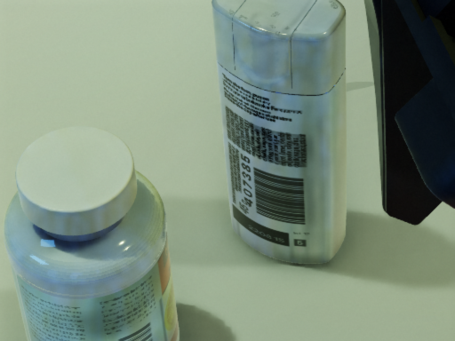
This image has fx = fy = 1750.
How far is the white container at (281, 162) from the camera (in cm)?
66.5
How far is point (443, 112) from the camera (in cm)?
31.3
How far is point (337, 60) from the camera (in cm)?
59.8
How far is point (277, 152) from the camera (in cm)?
62.6
